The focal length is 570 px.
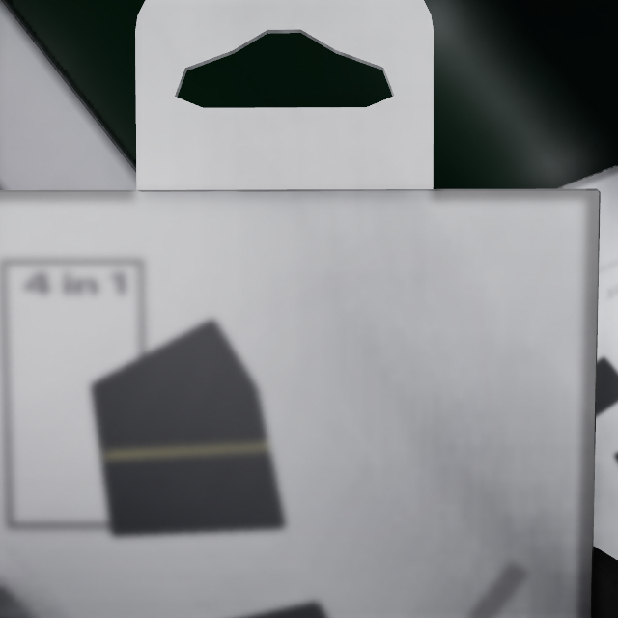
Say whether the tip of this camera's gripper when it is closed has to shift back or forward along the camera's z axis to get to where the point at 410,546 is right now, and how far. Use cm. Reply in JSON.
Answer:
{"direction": "back", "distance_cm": 1.7}

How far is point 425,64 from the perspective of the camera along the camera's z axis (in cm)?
8.4

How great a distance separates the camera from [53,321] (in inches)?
3.40

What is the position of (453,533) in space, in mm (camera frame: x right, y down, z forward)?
(22, 34, 88)

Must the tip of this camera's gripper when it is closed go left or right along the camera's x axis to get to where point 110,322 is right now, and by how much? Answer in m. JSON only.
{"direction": "left", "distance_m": 0.027}

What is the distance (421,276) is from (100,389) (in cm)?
5.1

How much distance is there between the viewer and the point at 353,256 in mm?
86

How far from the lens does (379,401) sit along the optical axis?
8.7cm

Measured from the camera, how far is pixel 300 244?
0.086m

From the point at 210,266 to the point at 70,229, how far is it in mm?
22

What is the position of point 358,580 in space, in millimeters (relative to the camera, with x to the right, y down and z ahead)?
(8, 42, 88)

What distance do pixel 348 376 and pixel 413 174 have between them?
32 millimetres

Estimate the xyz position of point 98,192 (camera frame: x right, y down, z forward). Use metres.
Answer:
(-0.032, -0.017, 0.086)

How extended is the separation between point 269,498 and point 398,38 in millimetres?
71

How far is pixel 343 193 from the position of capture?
0.085m

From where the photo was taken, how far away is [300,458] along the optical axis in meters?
0.087

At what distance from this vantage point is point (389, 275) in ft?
0.282

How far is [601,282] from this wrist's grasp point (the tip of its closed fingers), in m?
0.125

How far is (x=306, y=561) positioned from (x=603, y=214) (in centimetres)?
13.9

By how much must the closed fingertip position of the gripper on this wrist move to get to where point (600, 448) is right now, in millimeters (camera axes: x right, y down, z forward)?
(91, -4, 66)

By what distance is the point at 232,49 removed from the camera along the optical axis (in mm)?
84

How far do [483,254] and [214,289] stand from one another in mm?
41
